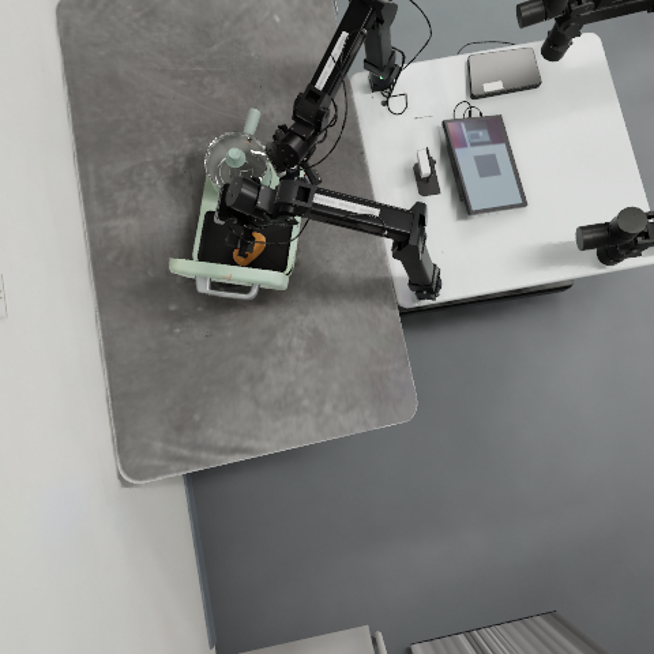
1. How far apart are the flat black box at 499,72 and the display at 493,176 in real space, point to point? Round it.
The direct distance between the flat black box at 499,72 and the display at 493,176 works out to 0.3m.
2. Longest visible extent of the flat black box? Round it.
Along its longest axis, the flat black box measures 0.2m.
